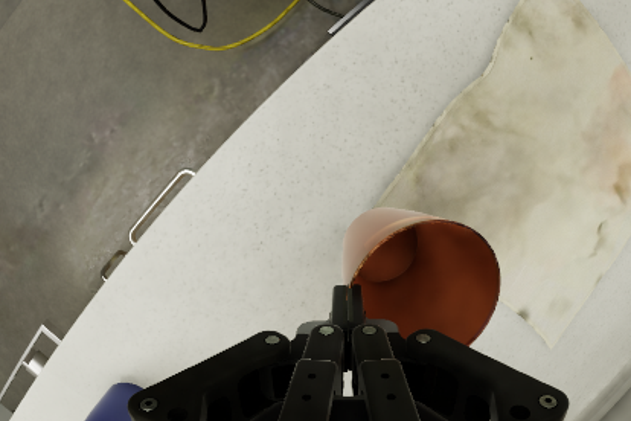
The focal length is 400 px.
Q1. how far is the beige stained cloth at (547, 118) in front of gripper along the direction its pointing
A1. 17.3 cm.

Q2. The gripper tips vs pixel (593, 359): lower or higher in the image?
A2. Higher.

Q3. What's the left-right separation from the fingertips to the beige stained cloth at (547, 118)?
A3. Right 18.2 cm.

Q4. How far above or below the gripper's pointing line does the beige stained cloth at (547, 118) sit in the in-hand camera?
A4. Up 8.1 cm.

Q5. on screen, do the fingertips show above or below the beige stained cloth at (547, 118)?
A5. Below.

